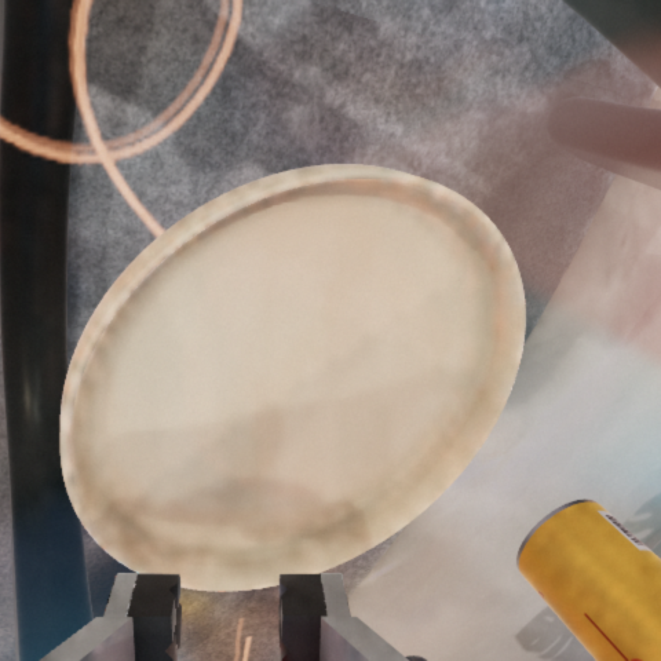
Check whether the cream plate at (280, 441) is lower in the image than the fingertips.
No
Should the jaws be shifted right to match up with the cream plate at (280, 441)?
Yes
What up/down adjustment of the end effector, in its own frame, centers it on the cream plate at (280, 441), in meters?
Down by 0.021 meters
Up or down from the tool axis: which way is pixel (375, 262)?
Up
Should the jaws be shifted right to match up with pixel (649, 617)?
Yes
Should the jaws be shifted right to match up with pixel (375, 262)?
Yes
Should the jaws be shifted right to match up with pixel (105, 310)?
No
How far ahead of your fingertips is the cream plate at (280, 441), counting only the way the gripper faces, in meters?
About 0.129 meters
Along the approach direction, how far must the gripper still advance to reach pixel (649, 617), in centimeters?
About 15.3 centimeters
